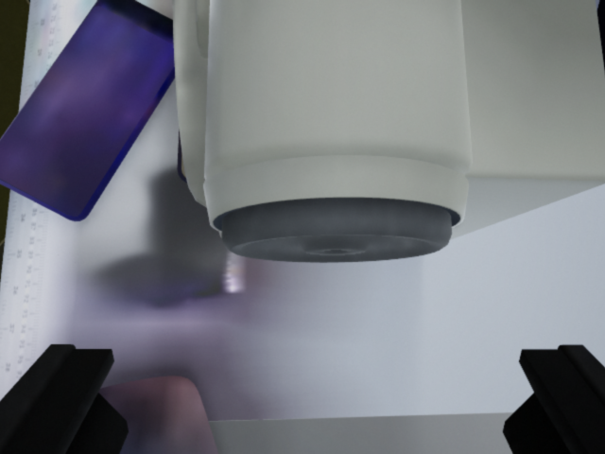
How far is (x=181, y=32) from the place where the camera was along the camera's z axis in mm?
278

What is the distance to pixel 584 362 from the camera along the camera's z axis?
87 millimetres

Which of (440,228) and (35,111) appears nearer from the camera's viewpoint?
(440,228)

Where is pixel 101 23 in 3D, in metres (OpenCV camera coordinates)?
(-0.147, -0.149, 0.350)

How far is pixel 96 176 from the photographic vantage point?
1.081 feet

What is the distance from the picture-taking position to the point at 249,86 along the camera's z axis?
0.482 feet

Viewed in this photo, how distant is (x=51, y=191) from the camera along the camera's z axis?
32.5cm

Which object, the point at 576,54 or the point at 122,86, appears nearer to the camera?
the point at 576,54

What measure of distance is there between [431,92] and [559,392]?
3.71 inches

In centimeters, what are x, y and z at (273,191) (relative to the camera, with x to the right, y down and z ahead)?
(-0.9, -1.1, 14.5)

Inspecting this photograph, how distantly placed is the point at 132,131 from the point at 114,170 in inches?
1.19

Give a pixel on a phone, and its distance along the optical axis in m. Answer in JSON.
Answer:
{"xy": [67, 116], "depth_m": 0.335}

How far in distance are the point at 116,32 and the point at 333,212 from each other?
0.29m

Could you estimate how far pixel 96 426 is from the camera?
3.62 inches

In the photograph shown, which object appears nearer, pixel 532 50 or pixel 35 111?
pixel 532 50

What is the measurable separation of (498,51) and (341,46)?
0.221ft

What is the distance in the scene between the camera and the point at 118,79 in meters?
0.34

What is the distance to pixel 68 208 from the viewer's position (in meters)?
0.32
